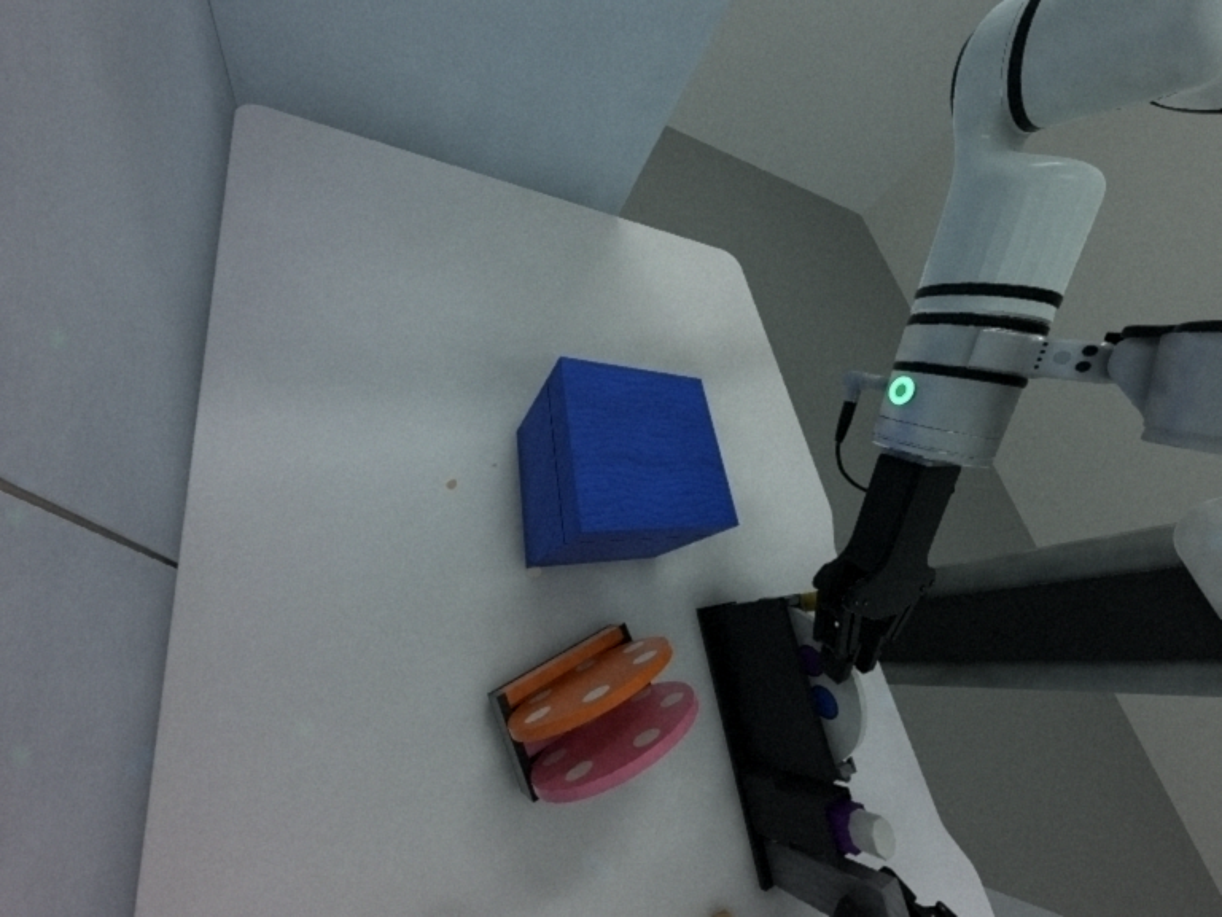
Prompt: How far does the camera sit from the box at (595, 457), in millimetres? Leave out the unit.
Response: 255

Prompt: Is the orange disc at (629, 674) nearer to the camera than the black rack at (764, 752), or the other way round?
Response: orange disc

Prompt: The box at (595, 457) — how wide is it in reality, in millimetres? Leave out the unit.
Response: 155

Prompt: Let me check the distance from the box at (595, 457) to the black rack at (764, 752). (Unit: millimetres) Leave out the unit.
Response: 266

